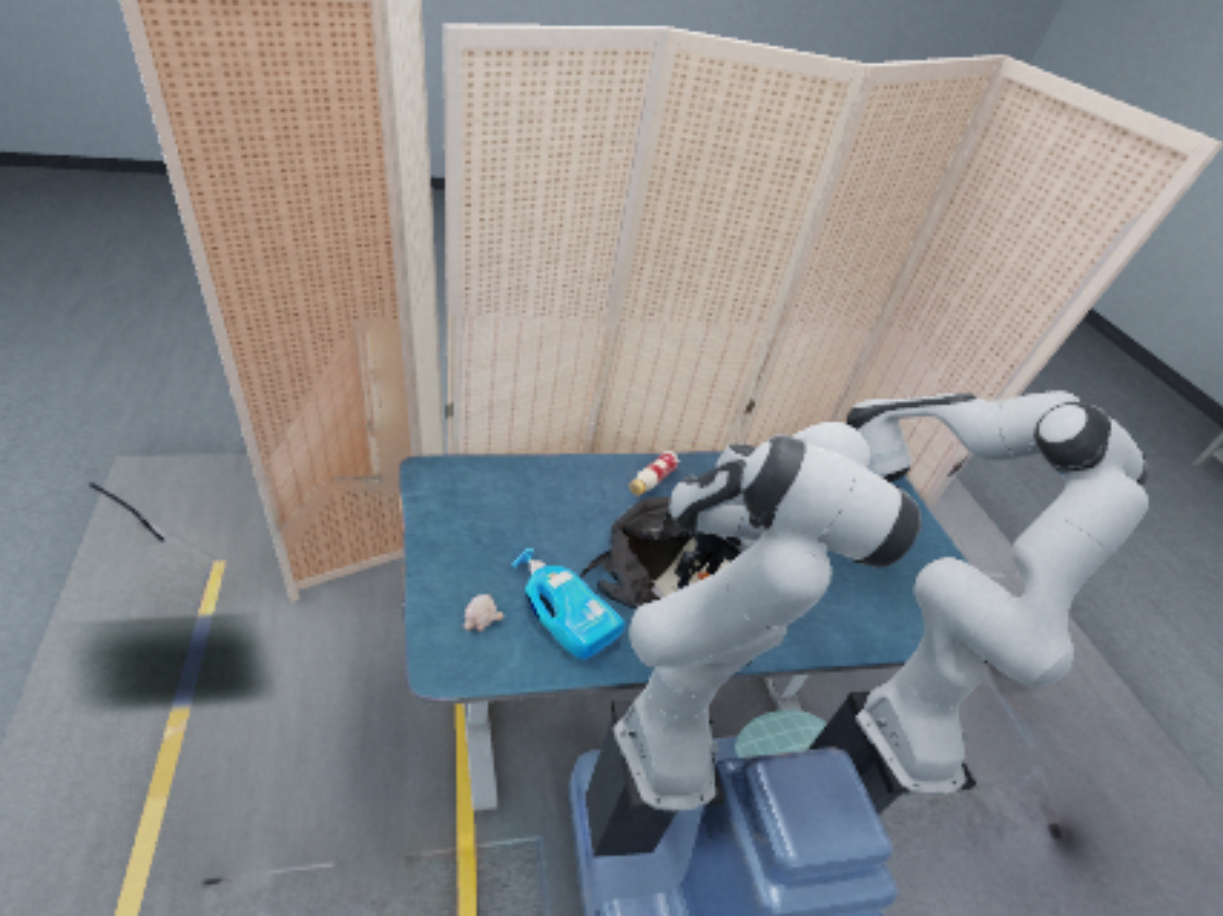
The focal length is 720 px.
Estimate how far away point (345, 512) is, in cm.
227.1
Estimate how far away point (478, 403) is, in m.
1.86
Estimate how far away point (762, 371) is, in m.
1.91
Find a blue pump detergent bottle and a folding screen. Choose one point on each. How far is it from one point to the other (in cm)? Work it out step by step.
Blue pump detergent bottle: pixel (598, 621), depth: about 147.5 cm
Folding screen: pixel (311, 145), depth: about 157.4 cm
Gap across the image: about 120.7 cm
Depth gap = 157.4 - 147.5 = 9.9 cm
Straight-line distance = sqrt(gap across the image^2 + depth gap^2) = sqrt(120.7^2 + 9.9^2) = 121.1 cm
